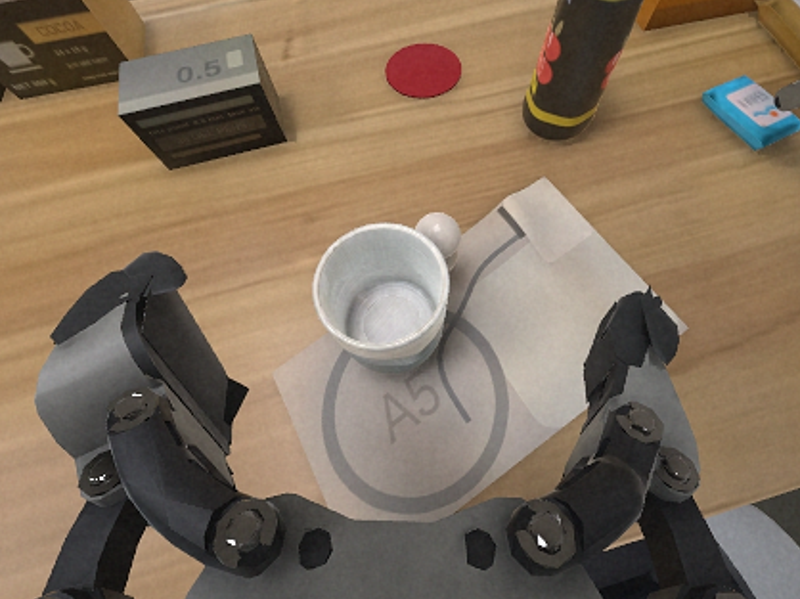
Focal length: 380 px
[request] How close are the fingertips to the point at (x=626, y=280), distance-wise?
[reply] 28.8 cm
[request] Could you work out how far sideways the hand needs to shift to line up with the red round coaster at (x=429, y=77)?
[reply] right: 2.5 cm
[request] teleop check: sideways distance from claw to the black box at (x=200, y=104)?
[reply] left: 19.6 cm
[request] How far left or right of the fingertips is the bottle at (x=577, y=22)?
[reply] right: 13.5 cm
